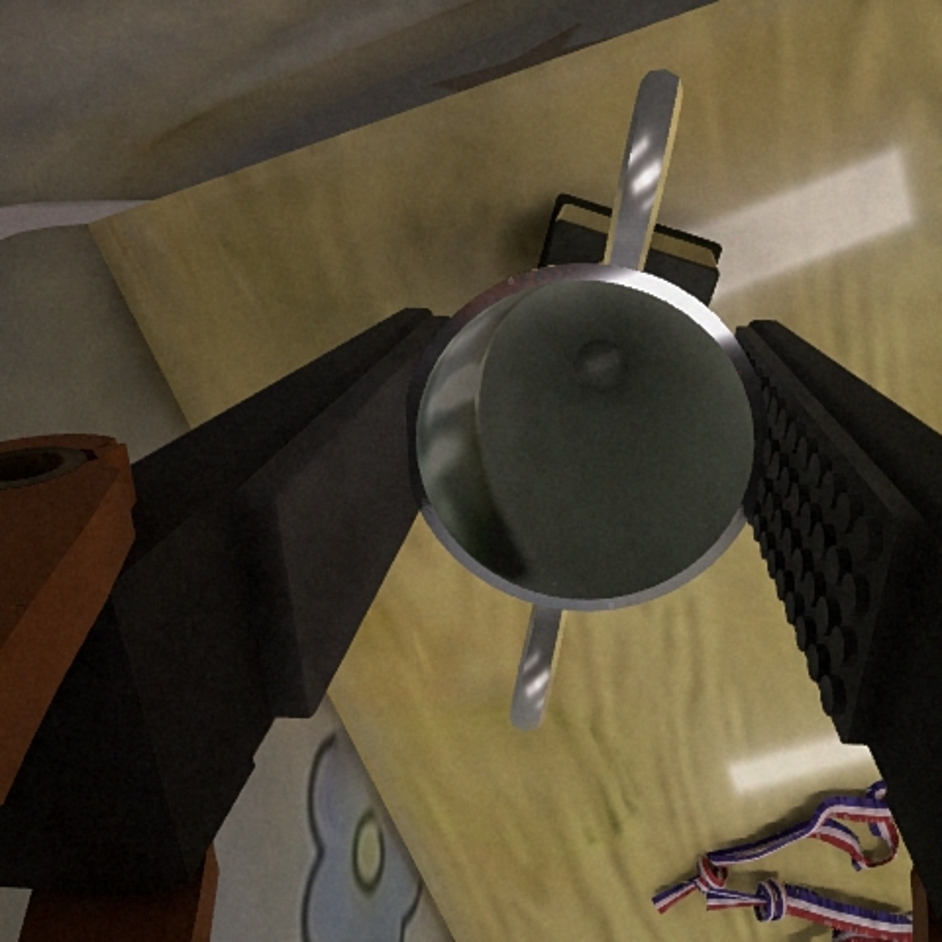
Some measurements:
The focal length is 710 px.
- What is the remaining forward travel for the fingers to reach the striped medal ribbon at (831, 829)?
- about 10.0cm
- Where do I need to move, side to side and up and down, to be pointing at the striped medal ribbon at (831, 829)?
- 9.7cm to the right, 21.3cm down
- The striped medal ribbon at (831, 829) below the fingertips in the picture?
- yes
